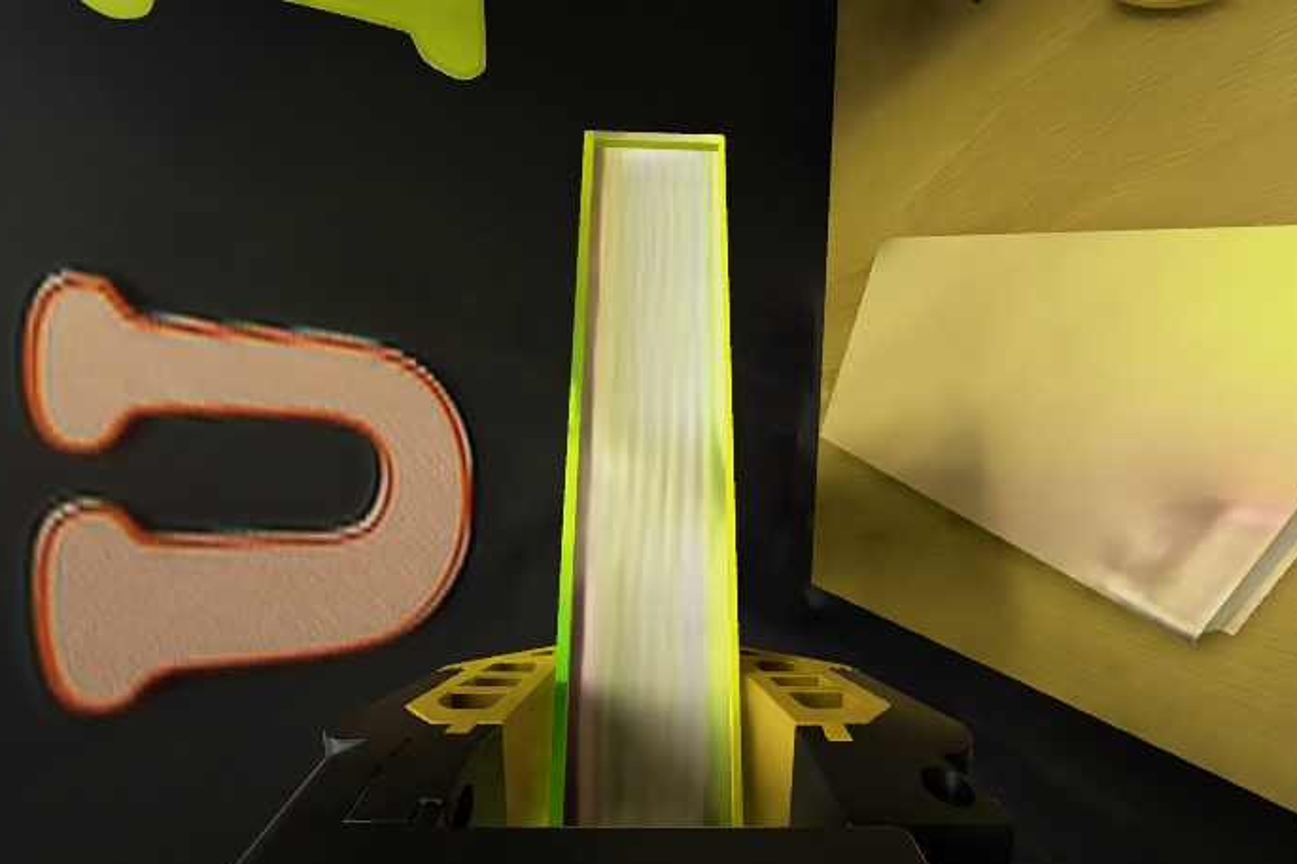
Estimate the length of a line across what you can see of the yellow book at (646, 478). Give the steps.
Physical span: about 3.8 cm
Edges: (565, 478), (733, 478)
Apparent span = 733 - 565 = 168 px
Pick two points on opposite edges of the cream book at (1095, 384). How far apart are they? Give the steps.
Physical span: about 19.1 cm
Edges: (1091, 232), (1102, 595)
Apparent span = sqrt((1102 - 1091)^2 + (595 - 232)^2) = 363 px
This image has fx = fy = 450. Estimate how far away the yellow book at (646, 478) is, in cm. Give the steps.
Depth = focal length * physical span / apparent span = 450 * 3.8 / 168 = 10.2 cm
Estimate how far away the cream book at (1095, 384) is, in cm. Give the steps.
Depth = focal length * physical span / apparent span = 450 * 19.1 / 363 = 23.7 cm
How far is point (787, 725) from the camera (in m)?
0.073
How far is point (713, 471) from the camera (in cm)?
10.7
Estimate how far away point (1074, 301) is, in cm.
24.8
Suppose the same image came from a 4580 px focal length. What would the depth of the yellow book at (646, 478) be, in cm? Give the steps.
Depth = focal length * physical span / apparent span = 4580 * 3.8 / 168 = 103.6 cm
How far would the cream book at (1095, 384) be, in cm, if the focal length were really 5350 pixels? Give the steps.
Depth = focal length * physical span / apparent span = 5350 * 19.1 / 363 = 281.5 cm
